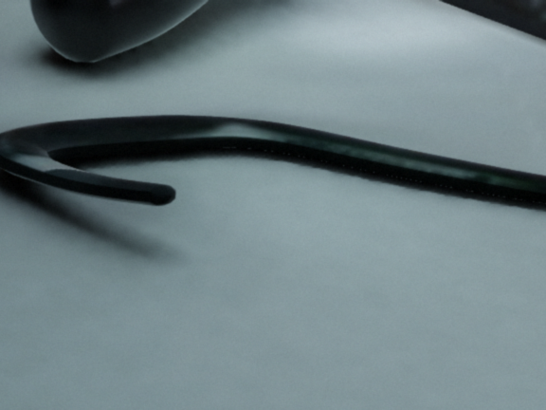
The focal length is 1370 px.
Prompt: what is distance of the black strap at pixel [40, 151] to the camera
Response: 0.255 meters

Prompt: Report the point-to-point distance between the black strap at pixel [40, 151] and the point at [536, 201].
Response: 0.096 meters

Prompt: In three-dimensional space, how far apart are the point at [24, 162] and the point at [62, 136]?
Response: 0.016 meters

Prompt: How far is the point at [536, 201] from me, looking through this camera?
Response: 0.268 meters

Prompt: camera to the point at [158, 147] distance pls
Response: 0.271 meters

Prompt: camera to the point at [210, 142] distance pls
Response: 0.275 meters

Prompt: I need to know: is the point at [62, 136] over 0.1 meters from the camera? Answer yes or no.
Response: Yes

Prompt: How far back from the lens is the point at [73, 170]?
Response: 0.245 meters

